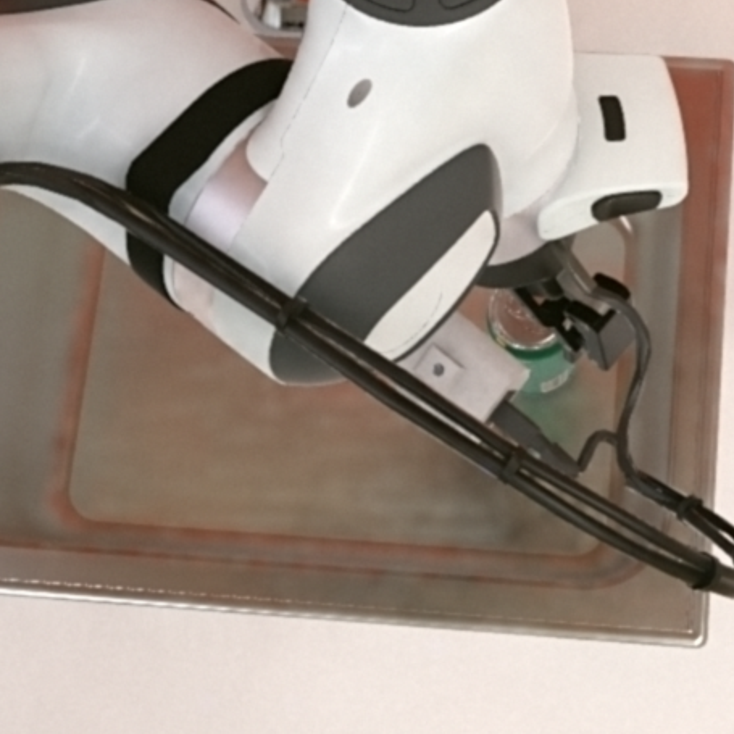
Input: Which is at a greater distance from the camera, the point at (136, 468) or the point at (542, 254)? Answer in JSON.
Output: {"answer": "point at (136, 468)"}
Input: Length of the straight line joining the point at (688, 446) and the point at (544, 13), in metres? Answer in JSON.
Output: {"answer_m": 0.366}
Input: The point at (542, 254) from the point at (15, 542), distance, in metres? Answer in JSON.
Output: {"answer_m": 0.374}
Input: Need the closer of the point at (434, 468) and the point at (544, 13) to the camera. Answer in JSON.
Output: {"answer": "point at (544, 13)"}
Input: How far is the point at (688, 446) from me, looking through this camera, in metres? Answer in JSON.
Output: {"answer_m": 0.750}
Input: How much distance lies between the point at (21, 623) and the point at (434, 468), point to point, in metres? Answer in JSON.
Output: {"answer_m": 0.274}
